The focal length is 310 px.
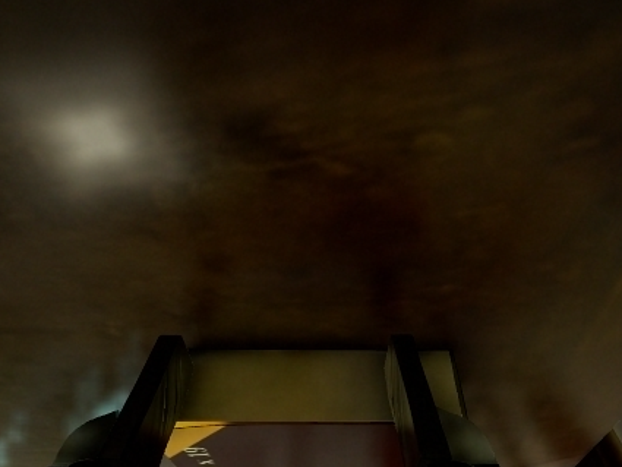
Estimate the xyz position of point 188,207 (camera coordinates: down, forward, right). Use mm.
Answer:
(-7, 86, -34)

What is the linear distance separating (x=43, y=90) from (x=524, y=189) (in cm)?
11.9

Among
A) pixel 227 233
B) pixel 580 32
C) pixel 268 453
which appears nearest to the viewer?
pixel 580 32

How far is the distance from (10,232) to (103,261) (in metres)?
0.03

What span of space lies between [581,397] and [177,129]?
8.16 inches

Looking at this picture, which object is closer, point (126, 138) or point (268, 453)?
point (126, 138)

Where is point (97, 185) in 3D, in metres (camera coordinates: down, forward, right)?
(-0.013, 0.083, -0.057)

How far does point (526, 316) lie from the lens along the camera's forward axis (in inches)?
4.38

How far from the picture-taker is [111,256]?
0.10 meters

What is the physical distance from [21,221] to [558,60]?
0.468 feet

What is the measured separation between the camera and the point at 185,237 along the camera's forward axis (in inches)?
3.65

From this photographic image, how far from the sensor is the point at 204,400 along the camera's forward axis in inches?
4.21

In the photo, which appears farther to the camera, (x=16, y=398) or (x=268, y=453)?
(x=16, y=398)

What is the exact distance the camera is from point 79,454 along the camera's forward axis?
0.08 metres

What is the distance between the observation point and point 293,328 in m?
0.12

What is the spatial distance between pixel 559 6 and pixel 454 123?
0.086 feet

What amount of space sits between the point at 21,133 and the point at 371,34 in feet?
0.28

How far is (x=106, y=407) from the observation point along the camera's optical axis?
158mm

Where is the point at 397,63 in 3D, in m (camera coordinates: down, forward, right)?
(-0.036, 0.065, 0.018)

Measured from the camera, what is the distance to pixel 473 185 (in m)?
0.08

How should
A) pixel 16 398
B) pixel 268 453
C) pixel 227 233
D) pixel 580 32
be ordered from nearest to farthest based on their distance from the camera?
pixel 580 32
pixel 227 233
pixel 268 453
pixel 16 398

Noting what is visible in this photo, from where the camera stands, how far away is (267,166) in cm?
7.9

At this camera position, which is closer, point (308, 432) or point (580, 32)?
point (580, 32)
